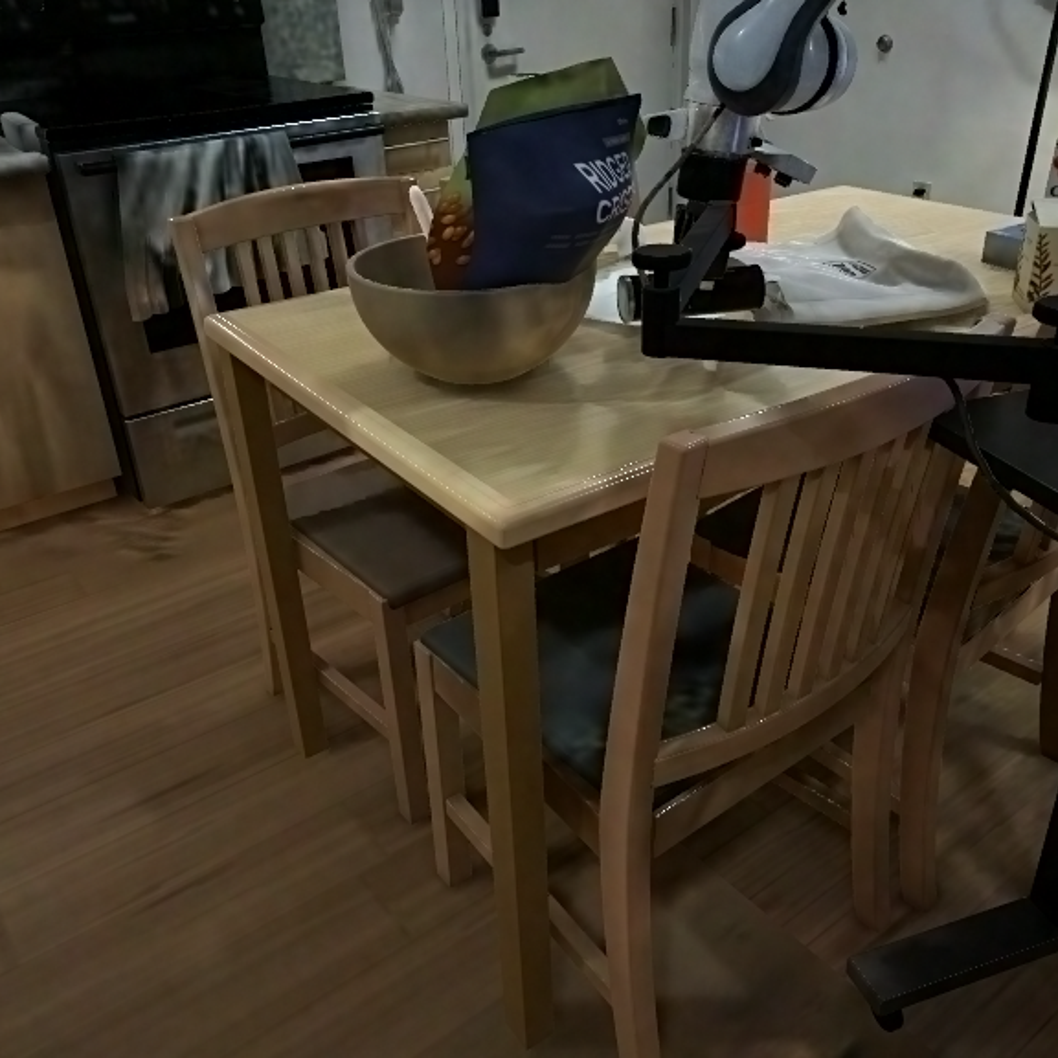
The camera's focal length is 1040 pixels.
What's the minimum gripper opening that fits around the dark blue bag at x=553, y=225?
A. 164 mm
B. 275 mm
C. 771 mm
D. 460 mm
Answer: A
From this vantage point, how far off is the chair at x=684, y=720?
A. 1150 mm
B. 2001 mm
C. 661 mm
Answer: A
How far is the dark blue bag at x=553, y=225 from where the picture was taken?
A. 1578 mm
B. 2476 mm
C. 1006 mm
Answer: C
